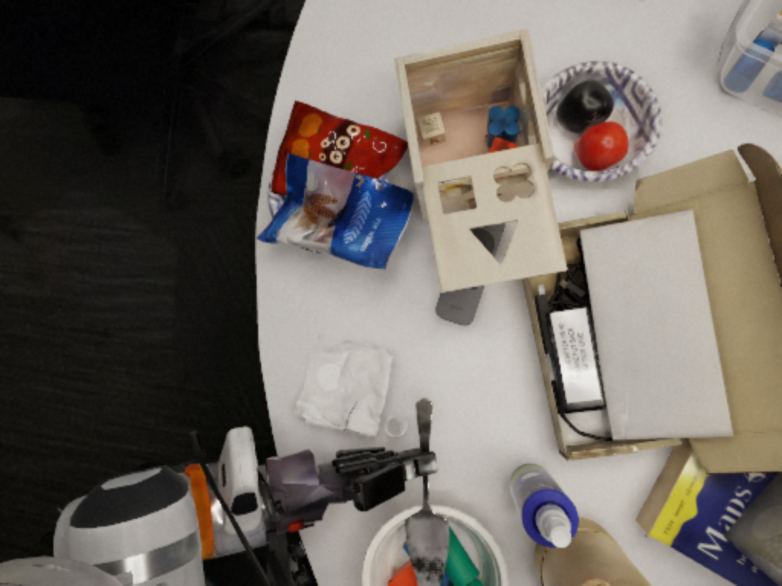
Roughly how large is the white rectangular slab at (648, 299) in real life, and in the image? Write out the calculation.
Real size: about 23.4 cm
Edge pixels: (634, 219), (672, 437)
Apparent size = sqrt((672 - 634)^2 + (437 - 219)^2) = 221 px
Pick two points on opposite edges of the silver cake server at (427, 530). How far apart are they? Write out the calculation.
Real size: about 4.7 cm
Edge pixels: (405, 530), (448, 530)
Apparent size = 448 - 405 = 43 px
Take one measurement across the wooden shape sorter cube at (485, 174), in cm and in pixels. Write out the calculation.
Real size: about 25.2 cm
Edge pixels: (461, 42), (505, 282)
Apparent size = sqrt((505 - 461)^2 + (282 - 42)^2) = 244 px
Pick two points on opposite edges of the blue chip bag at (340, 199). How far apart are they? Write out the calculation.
Real size: about 10.2 cm
Edge pixels: (325, 253), (349, 171)
Apparent size = sqrt((349 - 325)^2 + (253 - 171)^2) = 85 px
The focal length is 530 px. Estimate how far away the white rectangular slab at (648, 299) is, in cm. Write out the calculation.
Depth = focal length * real size / apparent size = 530 * 23.4 / 221 = 56.1 cm
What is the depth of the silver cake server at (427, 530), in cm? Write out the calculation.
Depth = focal length * real size / apparent size = 530 * 4.7 / 43 = 57.9 cm
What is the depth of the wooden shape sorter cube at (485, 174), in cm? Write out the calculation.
Depth = focal length * real size / apparent size = 530 * 25.2 / 244 = 54.7 cm
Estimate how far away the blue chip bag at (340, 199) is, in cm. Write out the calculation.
Depth = focal length * real size / apparent size = 530 * 10.2 / 85 = 63.6 cm
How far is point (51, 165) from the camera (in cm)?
164.8
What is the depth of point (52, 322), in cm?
158.0
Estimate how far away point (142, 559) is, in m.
0.39
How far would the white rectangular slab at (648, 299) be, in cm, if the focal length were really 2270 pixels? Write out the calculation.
Depth = focal length * real size / apparent size = 2270 * 23.4 / 221 = 240.4 cm
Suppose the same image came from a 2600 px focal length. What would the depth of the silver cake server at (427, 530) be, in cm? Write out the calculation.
Depth = focal length * real size / apparent size = 2600 * 4.7 / 43 = 284.2 cm
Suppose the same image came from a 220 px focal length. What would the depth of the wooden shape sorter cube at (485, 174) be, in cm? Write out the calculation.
Depth = focal length * real size / apparent size = 220 * 25.2 / 244 = 22.7 cm
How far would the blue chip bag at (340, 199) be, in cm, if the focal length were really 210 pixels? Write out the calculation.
Depth = focal length * real size / apparent size = 210 * 10.2 / 85 = 25.2 cm
